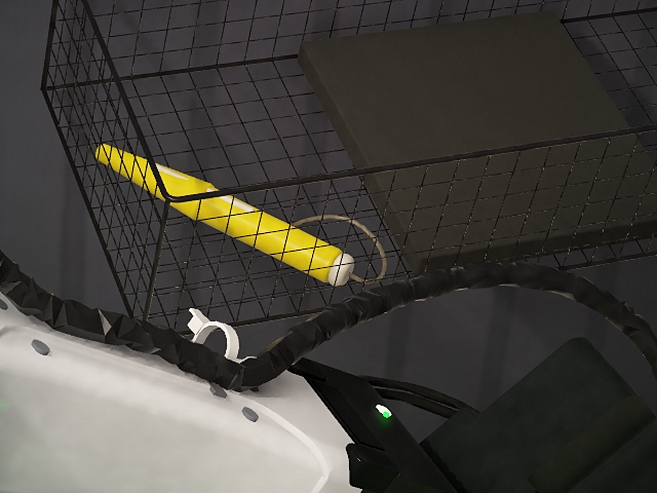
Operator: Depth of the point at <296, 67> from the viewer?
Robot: approx. 1111 mm
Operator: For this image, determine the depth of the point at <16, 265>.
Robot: approx. 714 mm
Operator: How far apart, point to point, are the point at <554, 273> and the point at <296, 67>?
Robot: approx. 219 mm
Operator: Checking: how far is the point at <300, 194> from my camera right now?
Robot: approx. 1155 mm
